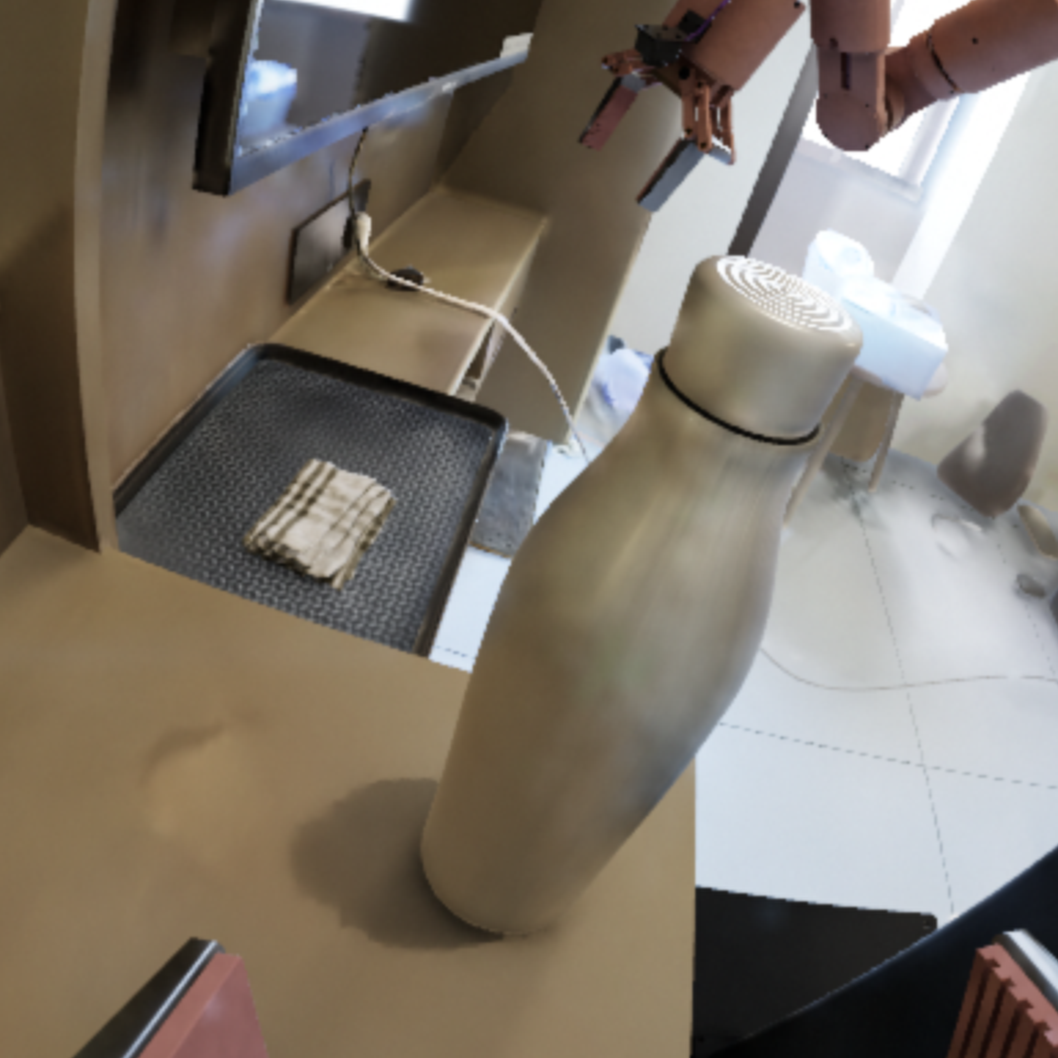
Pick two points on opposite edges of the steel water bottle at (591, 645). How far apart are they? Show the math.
Physical span ~ 8.1 cm
Edge pixels: (495, 601), (727, 709)
Apparent span = sqrt((727 - 495)**2 + (709 - 601)**2) = 256 px
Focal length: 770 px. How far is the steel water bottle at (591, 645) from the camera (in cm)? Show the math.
Depth = focal length * physical span / apparent span = 770 * 8.1 / 256 = 24.4 cm
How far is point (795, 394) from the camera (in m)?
0.18
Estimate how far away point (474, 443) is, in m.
0.76
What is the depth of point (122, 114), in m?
0.39
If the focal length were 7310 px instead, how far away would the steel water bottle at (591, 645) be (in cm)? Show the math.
Depth = focal length * physical span / apparent span = 7310 * 8.1 / 256 = 231.3 cm
